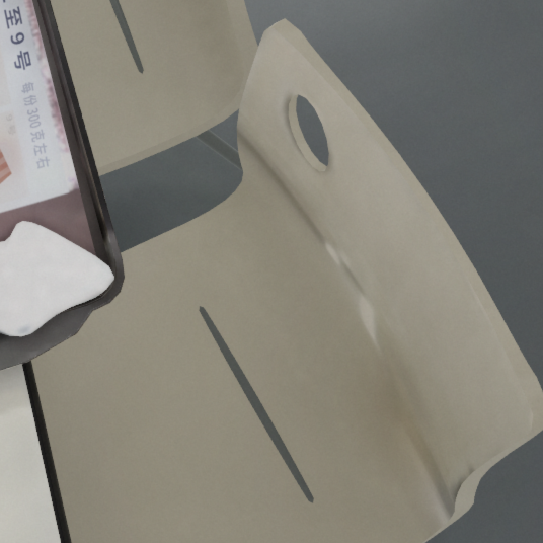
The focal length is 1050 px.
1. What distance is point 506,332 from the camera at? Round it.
approx. 27 in
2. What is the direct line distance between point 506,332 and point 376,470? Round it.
approx. 17 in
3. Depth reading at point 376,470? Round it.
approx. 43 in
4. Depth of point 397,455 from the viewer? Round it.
approx. 43 in
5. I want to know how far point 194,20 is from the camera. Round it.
approx. 49 in
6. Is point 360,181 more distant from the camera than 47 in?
no
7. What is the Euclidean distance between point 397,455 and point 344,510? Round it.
approx. 3 in
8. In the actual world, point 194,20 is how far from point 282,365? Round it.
approx. 17 in
